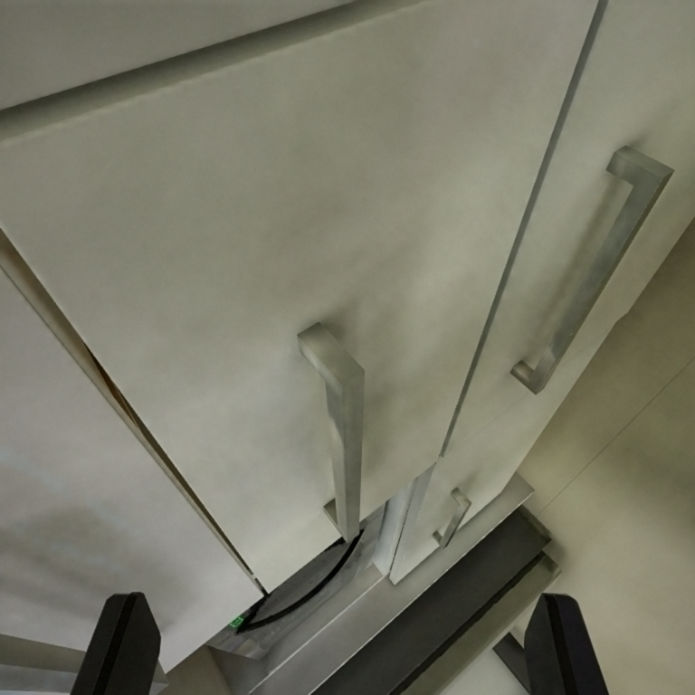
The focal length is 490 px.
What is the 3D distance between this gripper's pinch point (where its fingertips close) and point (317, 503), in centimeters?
27.3

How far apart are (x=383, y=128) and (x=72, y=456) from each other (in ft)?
0.50

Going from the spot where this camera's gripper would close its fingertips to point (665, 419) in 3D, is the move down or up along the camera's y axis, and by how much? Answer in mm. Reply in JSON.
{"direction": "down", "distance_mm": 65}

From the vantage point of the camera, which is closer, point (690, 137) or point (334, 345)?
point (334, 345)

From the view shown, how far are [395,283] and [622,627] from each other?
1.39 meters

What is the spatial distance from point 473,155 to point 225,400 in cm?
14.4

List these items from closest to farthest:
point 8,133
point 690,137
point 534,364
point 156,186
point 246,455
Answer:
point 8,133, point 156,186, point 246,455, point 690,137, point 534,364

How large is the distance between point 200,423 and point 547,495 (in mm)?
1166

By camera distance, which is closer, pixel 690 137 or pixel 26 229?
pixel 26 229

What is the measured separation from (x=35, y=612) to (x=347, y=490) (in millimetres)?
161

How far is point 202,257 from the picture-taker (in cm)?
14.9

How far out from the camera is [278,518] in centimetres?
34.3

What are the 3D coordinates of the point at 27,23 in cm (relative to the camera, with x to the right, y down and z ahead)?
(-6.0, -6.0, 9.2)

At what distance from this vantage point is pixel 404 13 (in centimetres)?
13.7

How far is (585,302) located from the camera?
361 millimetres

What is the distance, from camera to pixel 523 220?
28.1cm

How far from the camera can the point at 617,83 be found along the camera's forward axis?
9.35 inches

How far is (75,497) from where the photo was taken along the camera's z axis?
7.39 inches

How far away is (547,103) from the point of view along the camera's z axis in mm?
211

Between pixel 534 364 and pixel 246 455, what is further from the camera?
pixel 534 364

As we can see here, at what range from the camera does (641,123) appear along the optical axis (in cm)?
28.5

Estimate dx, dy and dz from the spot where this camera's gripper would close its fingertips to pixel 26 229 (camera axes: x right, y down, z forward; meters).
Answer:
(-0.072, -0.077, 0.001)

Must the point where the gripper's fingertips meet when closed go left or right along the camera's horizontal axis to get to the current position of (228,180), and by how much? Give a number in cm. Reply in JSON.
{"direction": "left", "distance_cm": 3.2}

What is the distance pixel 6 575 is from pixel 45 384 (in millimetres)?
103

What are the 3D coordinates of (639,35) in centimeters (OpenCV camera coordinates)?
(13.1, -14.0, 22.1)

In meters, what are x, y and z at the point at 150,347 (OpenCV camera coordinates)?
(-0.064, 0.000, 0.161)

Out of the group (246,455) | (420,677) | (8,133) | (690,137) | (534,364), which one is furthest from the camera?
(420,677)
